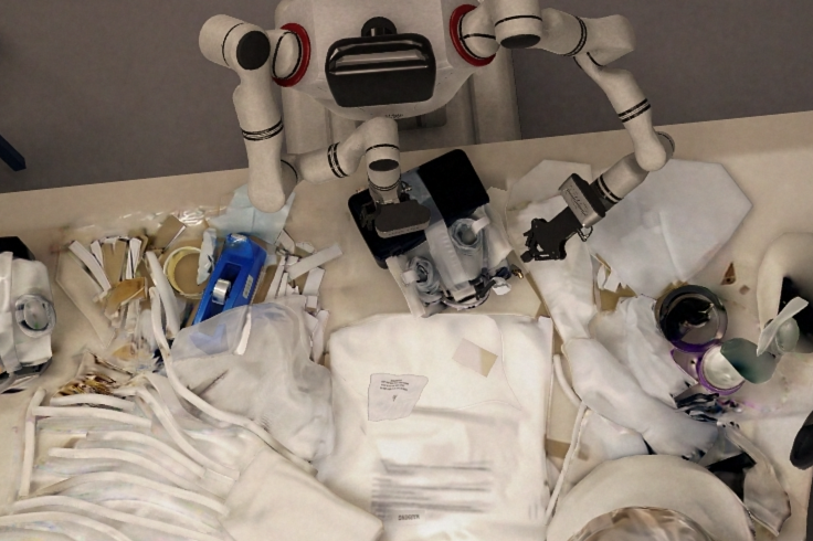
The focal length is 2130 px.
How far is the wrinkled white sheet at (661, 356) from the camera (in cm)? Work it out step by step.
Physical size ≈ 20.5 cm
Edges: (615, 308), (690, 387)
Size in the image = √((690 − 615)² + (387 − 308)²) = 109 px
Distance from the camera = focal length × physical size / size in the image = 2130 × 20.5 / 109 = 400.6 cm
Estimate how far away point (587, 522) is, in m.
3.724
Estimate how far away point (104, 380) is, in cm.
395.9
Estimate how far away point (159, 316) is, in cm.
393.3
